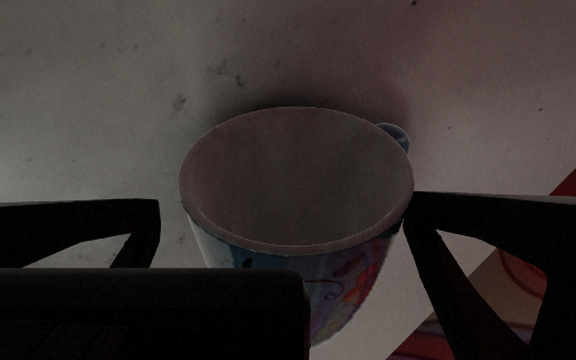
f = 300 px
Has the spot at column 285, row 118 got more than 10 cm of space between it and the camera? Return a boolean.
True

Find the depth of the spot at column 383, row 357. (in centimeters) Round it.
29 cm.

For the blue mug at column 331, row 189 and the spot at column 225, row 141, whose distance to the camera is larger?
The blue mug at column 331, row 189.

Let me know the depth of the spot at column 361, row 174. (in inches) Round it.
5 in.

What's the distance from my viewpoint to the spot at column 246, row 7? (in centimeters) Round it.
12 cm.

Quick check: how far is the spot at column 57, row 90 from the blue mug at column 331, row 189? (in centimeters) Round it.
12 cm.

